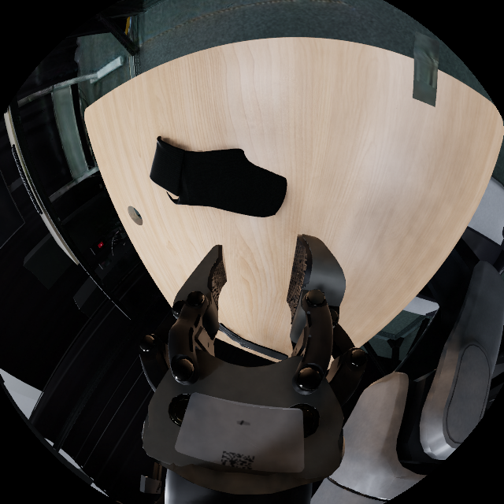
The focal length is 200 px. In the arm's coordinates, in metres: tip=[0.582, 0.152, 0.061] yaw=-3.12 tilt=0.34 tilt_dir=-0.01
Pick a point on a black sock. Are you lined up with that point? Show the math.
Black sock: pixel (196, 186)
Going straight down, the gripper lands at: (293, 191)
Gap right in the picture ≈ -0.118 m
Gap up in the picture ≈ -0.009 m (measured in the arm's xy plane; from this camera angle, the point appears above the landing spot)
Picture right, in the arm's axes = (cos(yaw), sin(yaw)) = (cos(-3.12), sin(-3.12)) = (-1.000, -0.022)
Picture up, in the arm's axes = (-sin(yaw), cos(yaw)) = (0.022, -1.000)
Move = gap right · picture right + gap up · picture up = -0.118 · (-1.000, -0.022) + (-0.009) · (0.022, -1.000) = (0.118, 0.012) m
Goal = tip + move = (0.582, 0.152) + (0.118, 0.012) = (0.700, 0.164) m
Distance to move = √(0.118² + 0.012²) = 0.119 m
Lined up (within 0.02 m)? 0.119 ≥ 0.02, so no
